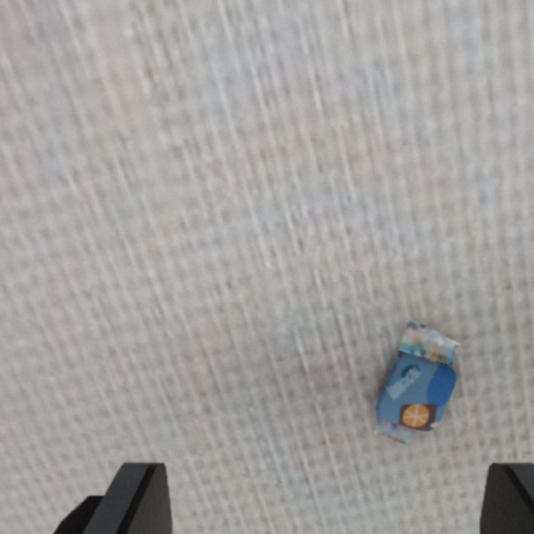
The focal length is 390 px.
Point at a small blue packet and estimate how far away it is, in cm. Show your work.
Position in the image: (409, 392)
Edge pixels: (389, 375), (449, 398)
Span in pixels = sqrt((449 - 389)**2 + (398 - 375)**2) = 64 px
Actual span ~ 3.4 cm
Distance = focal length * actual span / span in pixels = 390 * 3.4 / 64 = 20.7 cm
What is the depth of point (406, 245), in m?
0.192
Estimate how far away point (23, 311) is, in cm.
20.2
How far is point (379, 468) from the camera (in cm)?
22.9
